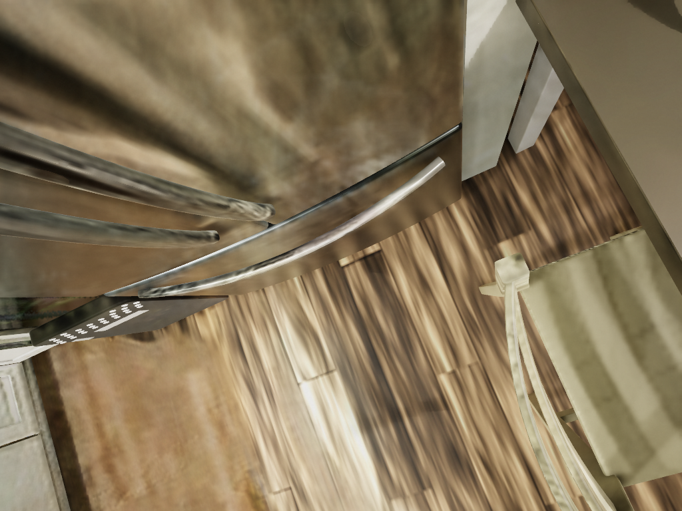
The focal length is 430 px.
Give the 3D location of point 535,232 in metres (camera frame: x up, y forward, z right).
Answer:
(0.072, 1.349, 0.609)

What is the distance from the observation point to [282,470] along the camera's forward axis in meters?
1.504

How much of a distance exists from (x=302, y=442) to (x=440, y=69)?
132.3 cm

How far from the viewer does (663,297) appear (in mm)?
714

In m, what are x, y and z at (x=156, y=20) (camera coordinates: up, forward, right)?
(0.163, 0.300, -0.128)

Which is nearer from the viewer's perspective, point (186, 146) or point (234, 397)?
point (186, 146)

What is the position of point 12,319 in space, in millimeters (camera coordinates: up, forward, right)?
(-175, 1189, -903)

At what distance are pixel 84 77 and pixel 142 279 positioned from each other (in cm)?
62.1

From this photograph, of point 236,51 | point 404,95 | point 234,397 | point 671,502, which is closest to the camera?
point 236,51

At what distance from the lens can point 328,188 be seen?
74.9 centimetres

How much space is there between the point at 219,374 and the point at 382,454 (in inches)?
25.49

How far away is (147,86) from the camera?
0.354 metres

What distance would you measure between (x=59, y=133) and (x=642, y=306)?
2.768 feet

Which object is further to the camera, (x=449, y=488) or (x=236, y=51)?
(x=449, y=488)

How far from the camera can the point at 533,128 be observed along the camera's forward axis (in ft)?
3.890

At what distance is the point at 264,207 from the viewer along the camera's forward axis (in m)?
0.626

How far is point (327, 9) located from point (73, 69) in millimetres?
201

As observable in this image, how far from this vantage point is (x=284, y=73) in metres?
0.411

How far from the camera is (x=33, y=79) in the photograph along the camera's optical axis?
0.998ft

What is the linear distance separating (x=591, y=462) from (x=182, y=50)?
900 mm

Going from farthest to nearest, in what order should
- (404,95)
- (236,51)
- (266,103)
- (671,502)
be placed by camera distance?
(671,502)
(404,95)
(266,103)
(236,51)

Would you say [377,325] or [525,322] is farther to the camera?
[377,325]

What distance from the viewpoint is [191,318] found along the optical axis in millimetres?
1641
